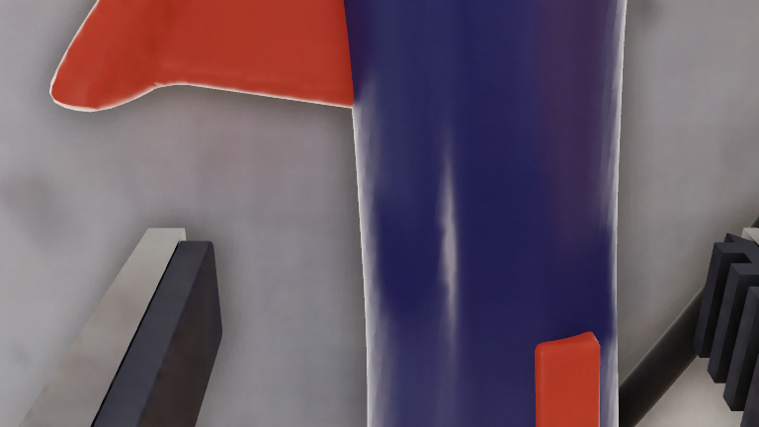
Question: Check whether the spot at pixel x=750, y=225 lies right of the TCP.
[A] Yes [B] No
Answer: [A] Yes

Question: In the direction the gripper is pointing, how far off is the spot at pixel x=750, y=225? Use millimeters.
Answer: 5 millimetres

